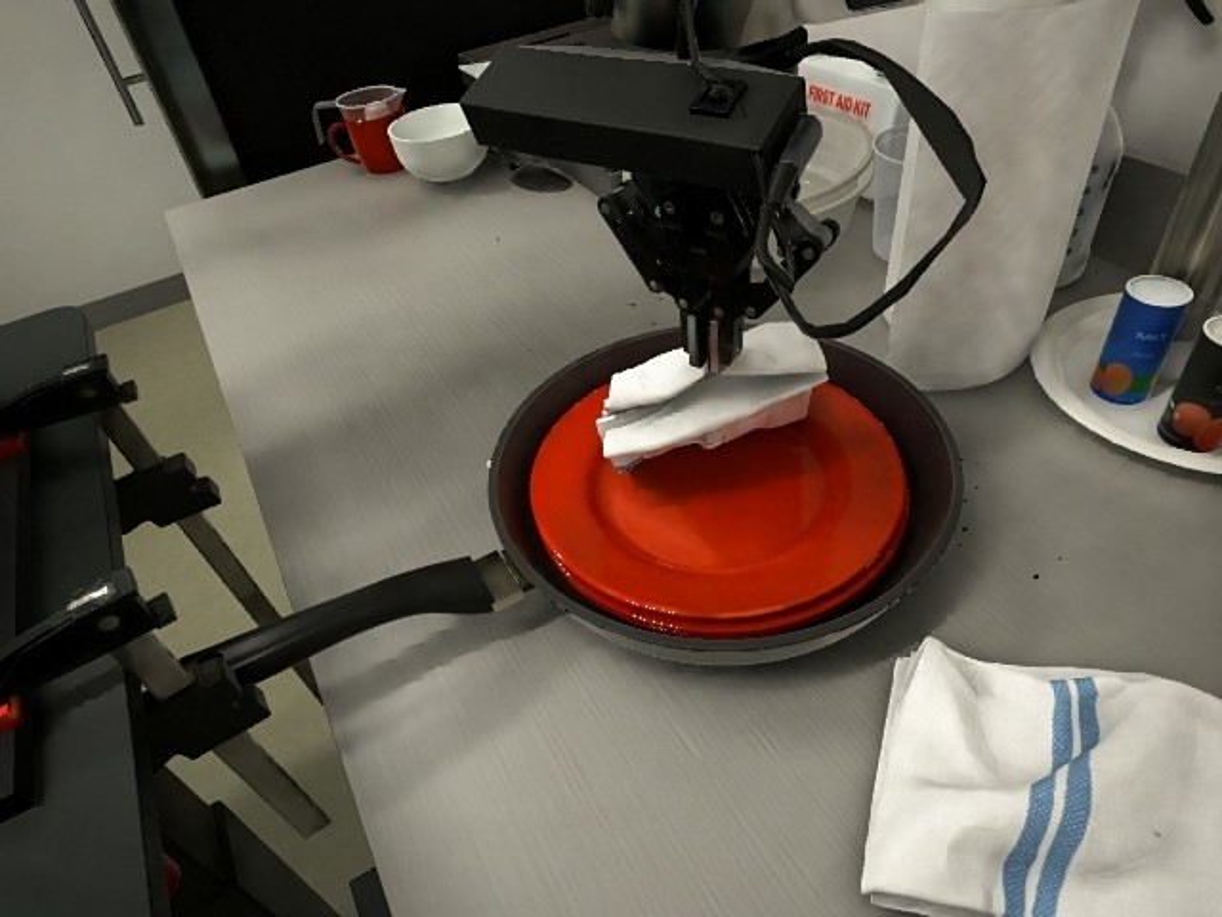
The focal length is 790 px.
Of the red mug and the blue salt shaker at x=1158, y=314, which lies nearer to the camera? Answer in a sentence.
The red mug and the blue salt shaker at x=1158, y=314 differ in depth, and the closer of them is the blue salt shaker.
When you look at this picture and think about how far things are from the camera, which would you say is nearer, the red plate at x=745, y=623 or the white bowl at x=443, y=155? Answer in a sentence.
The nearer to the camera, of the red plate at x=745, y=623 and the white bowl at x=443, y=155, is the red plate.
Can you estimate how long the blue salt shaker at x=1158, y=314 is, in inches? Answer in a sentence.
The maximum extent of the blue salt shaker at x=1158, y=314 is roughly 3.8 inches.
